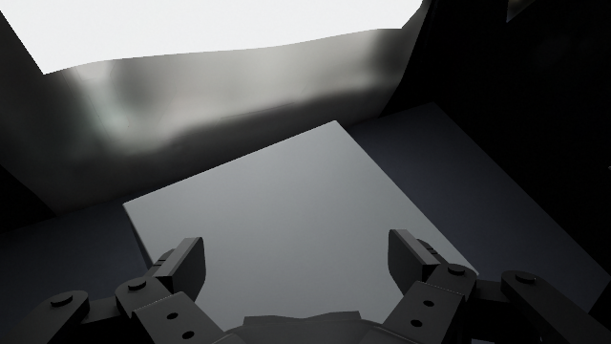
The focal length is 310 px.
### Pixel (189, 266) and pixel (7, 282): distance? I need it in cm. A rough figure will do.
~46 cm.

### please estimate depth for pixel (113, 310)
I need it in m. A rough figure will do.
~0.09 m.

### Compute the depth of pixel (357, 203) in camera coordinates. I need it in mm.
~320 mm.

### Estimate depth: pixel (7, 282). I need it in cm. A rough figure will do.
~41 cm.

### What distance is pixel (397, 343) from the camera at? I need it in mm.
~60 mm.

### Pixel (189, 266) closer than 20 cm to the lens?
Yep.

